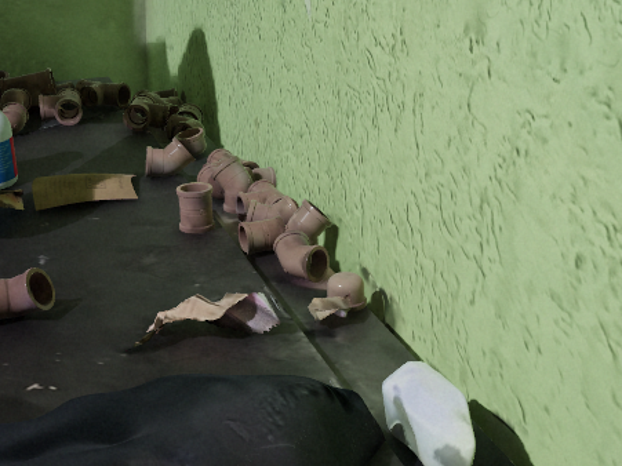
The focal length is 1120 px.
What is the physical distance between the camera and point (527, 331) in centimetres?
73.7

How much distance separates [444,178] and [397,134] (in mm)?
91

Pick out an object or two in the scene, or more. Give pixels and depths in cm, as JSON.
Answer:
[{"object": "crumpled brown scrap", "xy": [7, 197], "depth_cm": 116.0}]

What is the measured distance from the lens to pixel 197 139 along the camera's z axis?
4.542ft

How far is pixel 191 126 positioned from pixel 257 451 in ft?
2.790

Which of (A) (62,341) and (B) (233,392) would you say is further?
(A) (62,341)

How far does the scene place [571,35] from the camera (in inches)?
26.06

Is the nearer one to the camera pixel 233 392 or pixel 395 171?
pixel 233 392

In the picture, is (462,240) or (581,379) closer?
(581,379)

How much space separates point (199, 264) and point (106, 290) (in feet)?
0.301

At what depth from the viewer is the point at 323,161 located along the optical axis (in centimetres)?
108.8

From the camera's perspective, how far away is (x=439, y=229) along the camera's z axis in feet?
2.801

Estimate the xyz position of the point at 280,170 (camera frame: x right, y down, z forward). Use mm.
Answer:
(-33, -68, 1218)

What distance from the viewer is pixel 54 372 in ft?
2.712

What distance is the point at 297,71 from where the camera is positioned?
3.740ft

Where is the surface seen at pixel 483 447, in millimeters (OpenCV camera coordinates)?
(114, 142, 733)

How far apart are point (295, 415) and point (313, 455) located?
25 mm

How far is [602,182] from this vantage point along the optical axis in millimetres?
643
